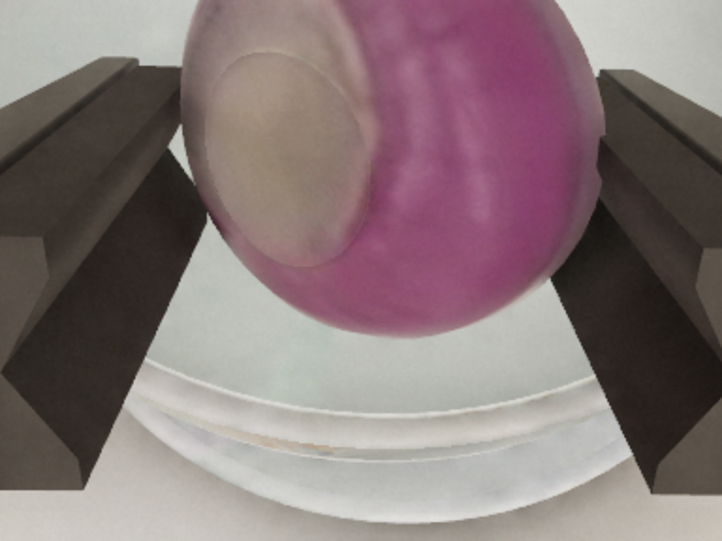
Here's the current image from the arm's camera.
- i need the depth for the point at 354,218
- 81 millimeters
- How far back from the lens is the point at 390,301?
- 87 millimeters
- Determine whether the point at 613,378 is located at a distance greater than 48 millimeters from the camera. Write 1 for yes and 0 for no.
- 1
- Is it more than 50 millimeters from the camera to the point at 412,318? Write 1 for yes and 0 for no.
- 1
